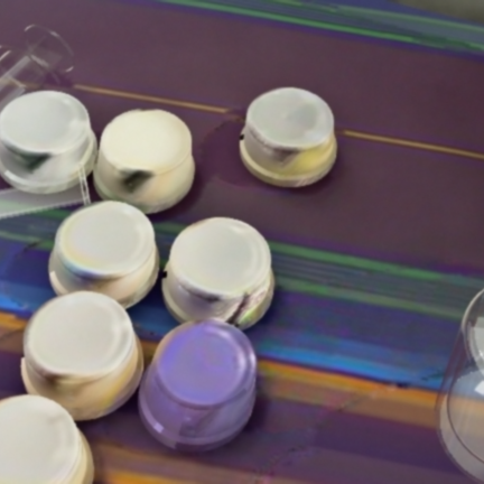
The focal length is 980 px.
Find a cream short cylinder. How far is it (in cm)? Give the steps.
Position in the image: (145, 160)
Edges: (99, 146), (193, 173)
Size in the image = √((193 − 99)² + (173 − 146)²) = 98 px
Physical size ≈ 3.2 cm
Distance from the camera = focal length × physical size / size in the image = 980 × 3.2 / 98 = 32.0 cm
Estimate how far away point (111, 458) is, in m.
0.27
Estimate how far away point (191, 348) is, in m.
0.27
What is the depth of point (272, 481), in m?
0.27
